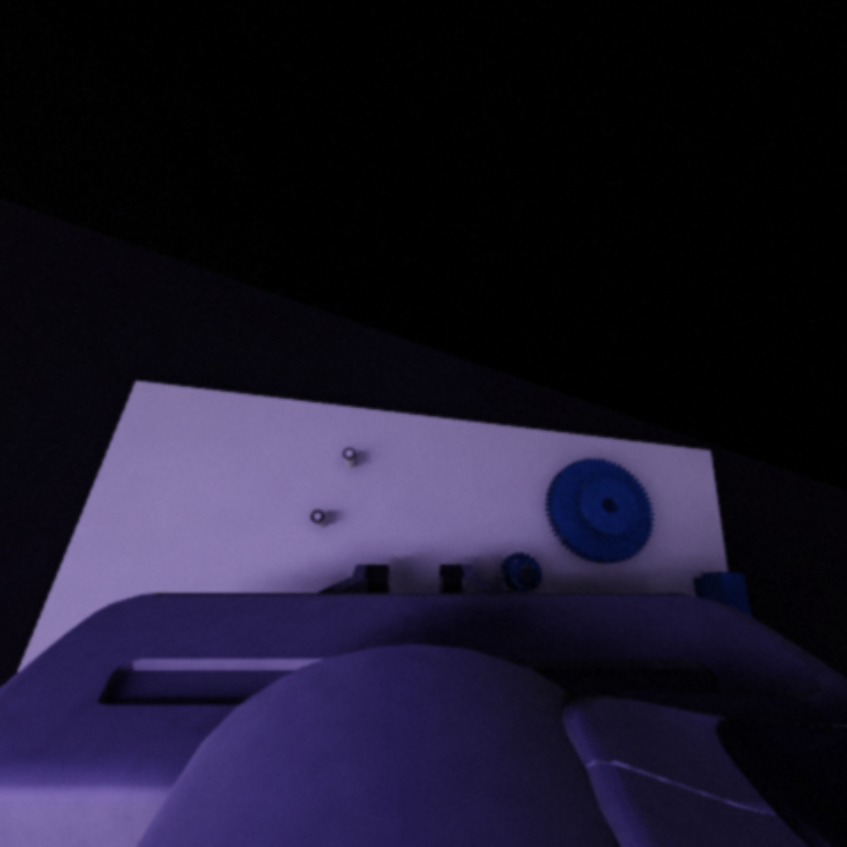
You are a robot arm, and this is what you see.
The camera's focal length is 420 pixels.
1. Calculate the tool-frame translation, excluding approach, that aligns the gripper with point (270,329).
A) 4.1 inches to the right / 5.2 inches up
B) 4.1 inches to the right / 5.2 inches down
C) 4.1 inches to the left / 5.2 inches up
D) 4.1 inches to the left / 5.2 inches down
C)
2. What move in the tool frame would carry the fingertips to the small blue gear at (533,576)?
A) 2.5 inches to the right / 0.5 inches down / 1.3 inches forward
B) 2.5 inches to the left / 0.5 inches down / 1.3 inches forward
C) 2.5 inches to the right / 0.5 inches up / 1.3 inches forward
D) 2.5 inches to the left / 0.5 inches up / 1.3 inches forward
A)
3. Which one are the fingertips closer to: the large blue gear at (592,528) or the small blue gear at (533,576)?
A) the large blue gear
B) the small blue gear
B)
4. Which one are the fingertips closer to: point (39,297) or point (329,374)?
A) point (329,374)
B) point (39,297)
A)
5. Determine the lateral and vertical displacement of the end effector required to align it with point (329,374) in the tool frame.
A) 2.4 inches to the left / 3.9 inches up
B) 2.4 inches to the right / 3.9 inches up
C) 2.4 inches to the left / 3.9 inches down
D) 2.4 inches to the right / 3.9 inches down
A)
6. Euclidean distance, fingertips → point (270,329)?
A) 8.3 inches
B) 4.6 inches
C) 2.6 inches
A)
